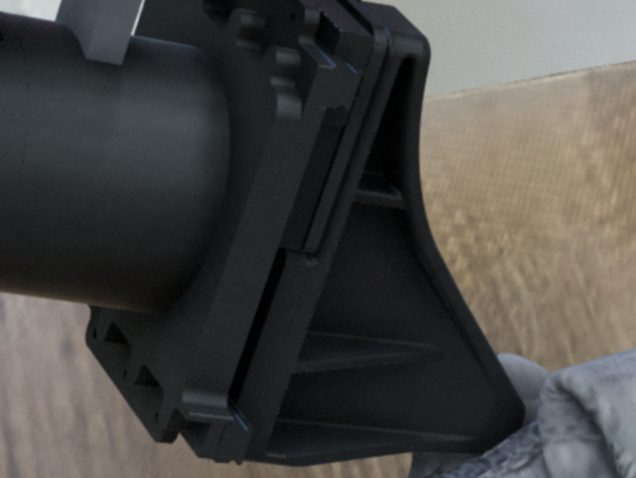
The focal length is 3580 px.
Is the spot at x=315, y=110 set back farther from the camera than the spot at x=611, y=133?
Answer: Nope
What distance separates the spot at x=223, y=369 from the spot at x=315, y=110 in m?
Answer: 0.059 m or so.
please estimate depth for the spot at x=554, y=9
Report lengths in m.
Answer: It's roughly 2.077 m from the lens.
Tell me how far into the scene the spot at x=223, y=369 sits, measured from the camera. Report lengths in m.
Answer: 0.738 m or so.
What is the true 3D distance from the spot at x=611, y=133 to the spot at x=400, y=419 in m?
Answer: Somewhere around 0.179 m.
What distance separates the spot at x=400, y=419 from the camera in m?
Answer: The depth is 0.794 m.
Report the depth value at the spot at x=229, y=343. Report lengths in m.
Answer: Roughly 0.736 m from the viewpoint.
